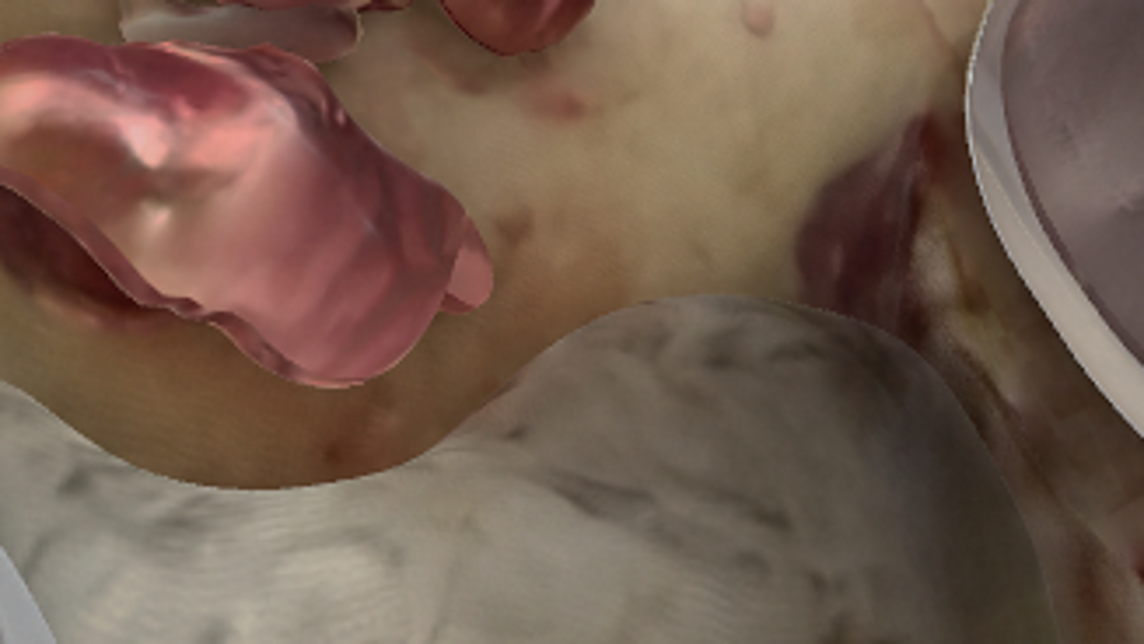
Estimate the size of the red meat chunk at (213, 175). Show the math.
Actual size: about 9.4 cm
Opposite edges: (35, 35), (419, 337)
Size in the image = sqrt((419 - 35)^2 + (337 - 35)^2) = 489 px
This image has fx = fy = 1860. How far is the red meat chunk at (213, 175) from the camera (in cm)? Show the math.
Depth = focal length * actual size / size in the image = 1860 * 9.4 / 489 = 35.8 cm
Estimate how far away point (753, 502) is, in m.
0.406
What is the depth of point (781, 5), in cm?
50.0
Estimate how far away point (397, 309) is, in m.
0.385
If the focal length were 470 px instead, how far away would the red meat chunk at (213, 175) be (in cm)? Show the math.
Depth = focal length * actual size / size in the image = 470 * 9.4 / 489 = 9.0 cm
